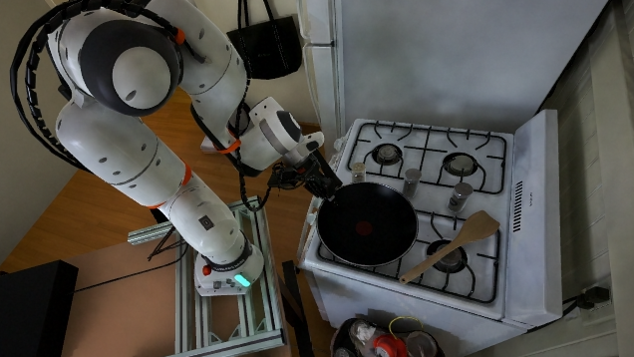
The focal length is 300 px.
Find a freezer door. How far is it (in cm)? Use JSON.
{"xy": [320, 36], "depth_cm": 101.3}
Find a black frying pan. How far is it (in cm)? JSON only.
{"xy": [358, 234], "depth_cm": 85.8}
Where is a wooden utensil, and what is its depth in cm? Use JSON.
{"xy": [482, 229], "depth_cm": 80.0}
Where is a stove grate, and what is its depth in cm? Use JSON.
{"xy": [463, 296], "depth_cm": 76.3}
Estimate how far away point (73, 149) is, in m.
0.411
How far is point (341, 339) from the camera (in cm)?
120.0
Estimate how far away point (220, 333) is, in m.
0.899
